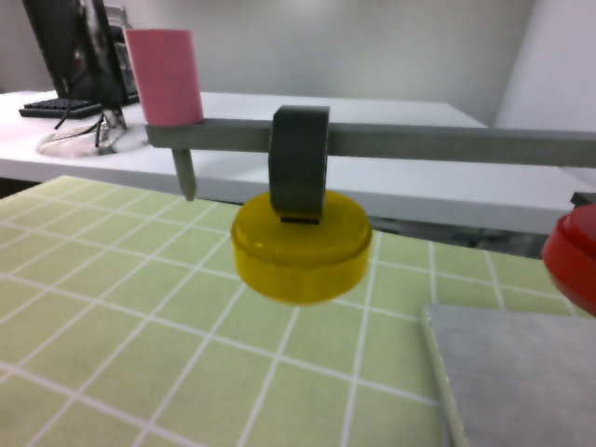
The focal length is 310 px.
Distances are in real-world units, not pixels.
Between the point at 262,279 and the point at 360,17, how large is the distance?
35.62 inches

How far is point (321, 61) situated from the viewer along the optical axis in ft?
2.848

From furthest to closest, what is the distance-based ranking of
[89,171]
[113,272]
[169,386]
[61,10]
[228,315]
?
[61,10] → [89,171] → [113,272] → [228,315] → [169,386]

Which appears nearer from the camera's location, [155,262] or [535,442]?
[535,442]

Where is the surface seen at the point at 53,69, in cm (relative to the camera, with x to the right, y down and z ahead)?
(-38.9, -24.5, 48.5)

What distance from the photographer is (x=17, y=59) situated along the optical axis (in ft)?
4.062

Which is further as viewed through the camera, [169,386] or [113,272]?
[113,272]

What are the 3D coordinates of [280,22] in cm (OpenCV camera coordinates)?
(-4.8, -56.2, 85.4)

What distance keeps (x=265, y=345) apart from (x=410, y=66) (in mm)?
858

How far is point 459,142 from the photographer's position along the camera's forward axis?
0.253 feet

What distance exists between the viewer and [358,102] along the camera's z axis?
2.591 feet

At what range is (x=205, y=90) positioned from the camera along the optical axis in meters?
1.031

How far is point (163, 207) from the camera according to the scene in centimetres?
29.3

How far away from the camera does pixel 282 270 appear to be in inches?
3.21

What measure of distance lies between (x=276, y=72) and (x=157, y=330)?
915mm

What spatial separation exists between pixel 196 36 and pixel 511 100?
896 millimetres

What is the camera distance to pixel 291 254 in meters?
0.081
